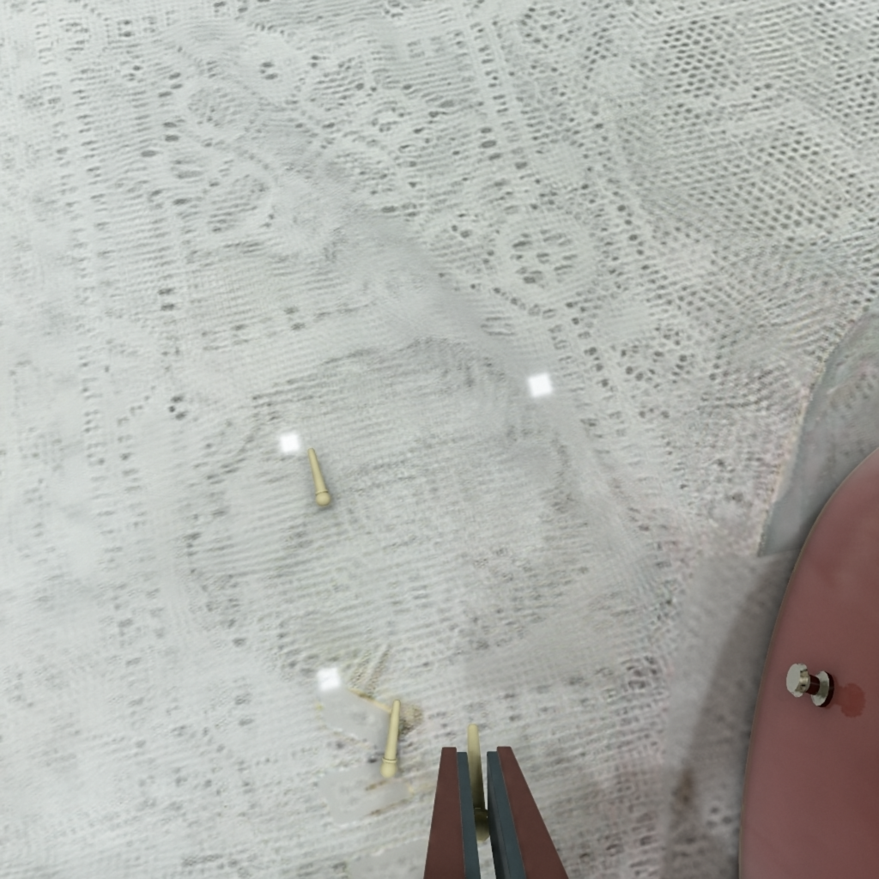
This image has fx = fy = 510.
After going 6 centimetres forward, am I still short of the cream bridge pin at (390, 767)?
yes

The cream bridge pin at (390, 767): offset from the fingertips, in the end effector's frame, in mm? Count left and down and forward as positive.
[+32, +31, +76]

